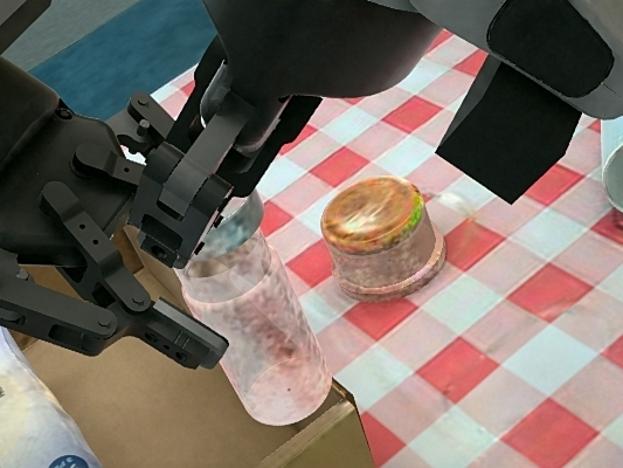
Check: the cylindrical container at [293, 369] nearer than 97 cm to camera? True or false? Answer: true
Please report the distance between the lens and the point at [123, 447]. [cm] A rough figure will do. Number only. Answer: 69
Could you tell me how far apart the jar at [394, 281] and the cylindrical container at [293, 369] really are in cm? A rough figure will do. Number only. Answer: 25
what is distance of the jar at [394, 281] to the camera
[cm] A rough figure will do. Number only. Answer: 71
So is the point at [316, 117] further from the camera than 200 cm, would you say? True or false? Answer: false
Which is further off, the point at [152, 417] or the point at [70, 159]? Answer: point at [152, 417]
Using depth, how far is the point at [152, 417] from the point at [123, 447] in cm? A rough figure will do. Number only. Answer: 3
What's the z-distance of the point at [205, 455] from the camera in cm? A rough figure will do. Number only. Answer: 66
